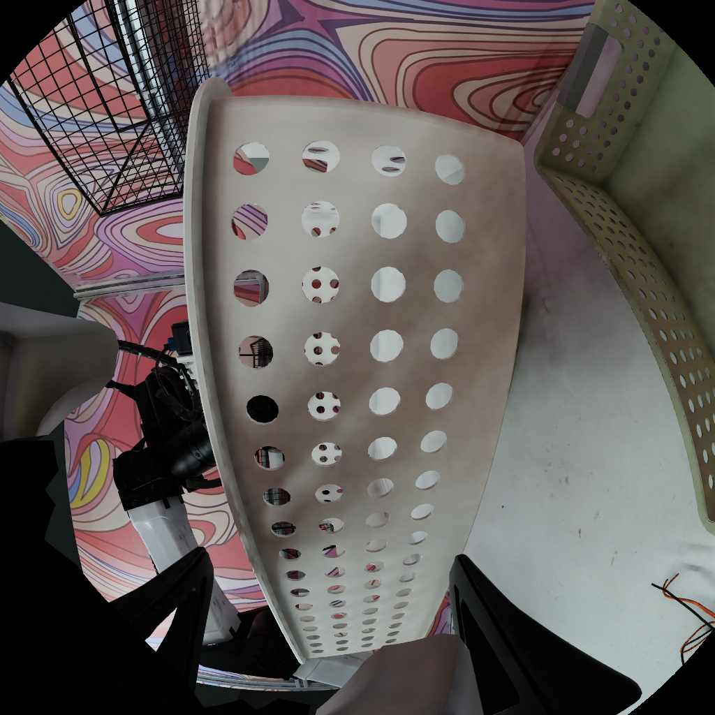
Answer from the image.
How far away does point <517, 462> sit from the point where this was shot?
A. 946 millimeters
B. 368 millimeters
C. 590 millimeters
B

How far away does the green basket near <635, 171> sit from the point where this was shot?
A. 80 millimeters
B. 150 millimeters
B

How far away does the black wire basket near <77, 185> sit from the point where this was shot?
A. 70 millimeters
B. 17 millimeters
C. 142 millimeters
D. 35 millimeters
C

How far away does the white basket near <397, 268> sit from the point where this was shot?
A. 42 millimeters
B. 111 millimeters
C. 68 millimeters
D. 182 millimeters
C

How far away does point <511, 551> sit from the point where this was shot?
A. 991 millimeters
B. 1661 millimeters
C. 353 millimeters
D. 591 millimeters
C

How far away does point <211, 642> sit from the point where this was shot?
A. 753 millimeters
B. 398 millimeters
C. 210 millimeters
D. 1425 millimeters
C

